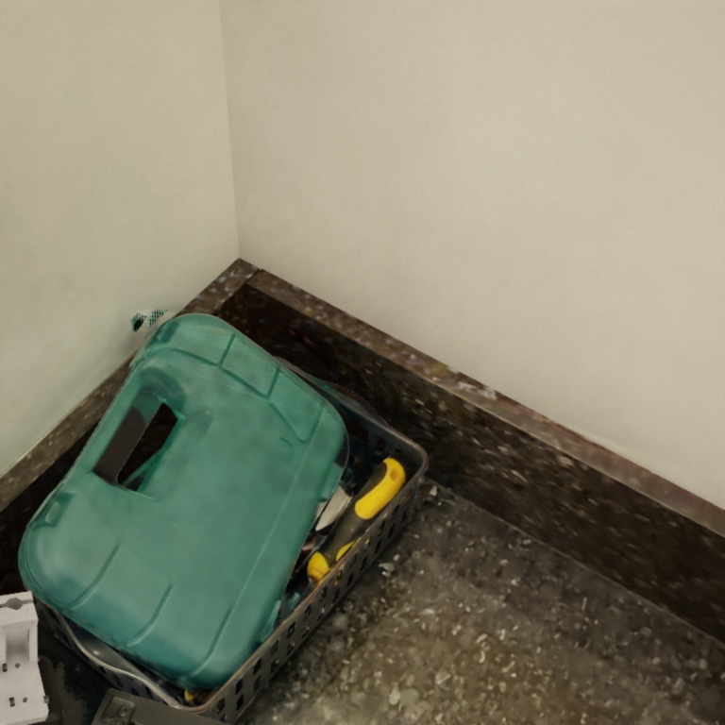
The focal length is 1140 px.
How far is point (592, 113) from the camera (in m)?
0.620
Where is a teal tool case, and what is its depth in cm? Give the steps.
Pixel: (242, 520)
Opposite edges: (91, 434), (295, 565)
Size in pixels = √((295 − 91)² + (565 − 434)²) = 242 px
Physical size ≈ 16.4 cm
Depth = focal length × physical size ÷ size in pixels = 1140 × 16.4 ÷ 242 = 77.3 cm
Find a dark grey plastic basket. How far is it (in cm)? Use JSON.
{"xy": [362, 410], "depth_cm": 85.7}
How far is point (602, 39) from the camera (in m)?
0.586
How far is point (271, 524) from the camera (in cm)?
78.2
